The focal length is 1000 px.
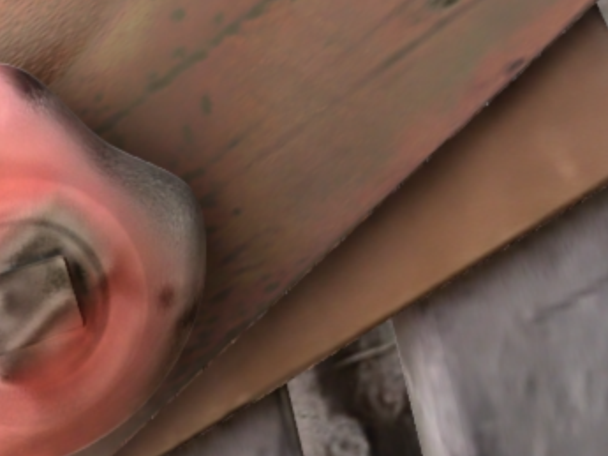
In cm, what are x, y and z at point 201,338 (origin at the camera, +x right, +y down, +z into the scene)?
(-2.3, 2.5, 22.8)

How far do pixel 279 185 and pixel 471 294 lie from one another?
2.46 inches

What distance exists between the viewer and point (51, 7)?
218 mm

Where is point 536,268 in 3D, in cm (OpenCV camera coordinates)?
(5.9, 1.0, 26.8)

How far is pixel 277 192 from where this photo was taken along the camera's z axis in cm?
23.2

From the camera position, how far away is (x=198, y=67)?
0.744 ft

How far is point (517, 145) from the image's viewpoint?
0.852 ft

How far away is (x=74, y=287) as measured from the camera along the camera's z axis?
18.8 cm

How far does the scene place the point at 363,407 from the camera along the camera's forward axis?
121.2 centimetres

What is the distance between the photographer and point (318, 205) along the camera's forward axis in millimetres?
235

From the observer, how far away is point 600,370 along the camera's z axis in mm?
273

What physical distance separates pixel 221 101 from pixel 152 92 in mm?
16

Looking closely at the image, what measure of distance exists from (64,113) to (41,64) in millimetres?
31

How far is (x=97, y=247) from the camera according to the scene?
0.194 meters

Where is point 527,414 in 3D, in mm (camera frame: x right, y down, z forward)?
(56, 47, 267)
